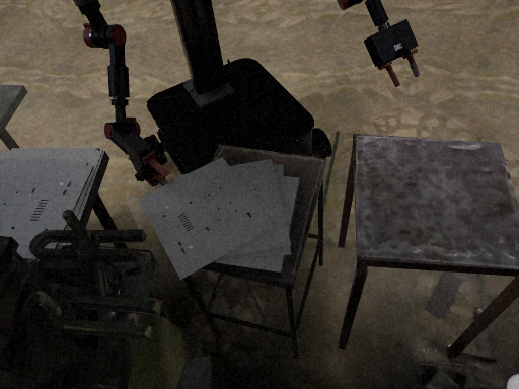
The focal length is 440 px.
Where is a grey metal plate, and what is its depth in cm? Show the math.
Location: (232, 216)
Edge pixels: (159, 239), (247, 190)
Size in the image = sqrt((247 - 159)**2 + (239 - 190)**2) = 101 px
Real size ~ 25.8 cm
Depth = focal length * real size / size in the image = 440 * 25.8 / 101 = 112.4 cm
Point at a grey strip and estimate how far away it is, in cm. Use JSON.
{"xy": [438, 298], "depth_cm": 158.2}
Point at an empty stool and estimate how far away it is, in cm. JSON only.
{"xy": [470, 181], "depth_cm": 113.2}
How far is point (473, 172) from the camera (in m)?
1.149
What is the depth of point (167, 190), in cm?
117.7
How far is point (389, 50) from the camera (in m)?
1.305
